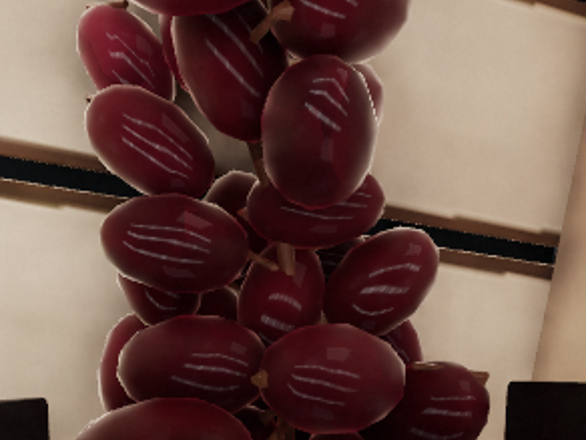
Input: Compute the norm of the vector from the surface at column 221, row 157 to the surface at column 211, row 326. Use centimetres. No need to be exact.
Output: Around 5 centimetres, point to point.
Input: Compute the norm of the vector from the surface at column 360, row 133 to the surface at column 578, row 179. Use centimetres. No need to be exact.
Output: Around 10 centimetres, point to point.
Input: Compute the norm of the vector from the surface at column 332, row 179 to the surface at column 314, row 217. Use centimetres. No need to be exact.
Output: Around 2 centimetres, point to point.
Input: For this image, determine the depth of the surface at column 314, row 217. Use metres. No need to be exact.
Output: The surface at column 314, row 217 sits about 0.09 metres away.
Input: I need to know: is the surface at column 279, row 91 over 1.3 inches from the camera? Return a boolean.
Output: True
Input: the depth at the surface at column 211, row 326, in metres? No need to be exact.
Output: The surface at column 211, row 326 sits about 0.08 metres away.
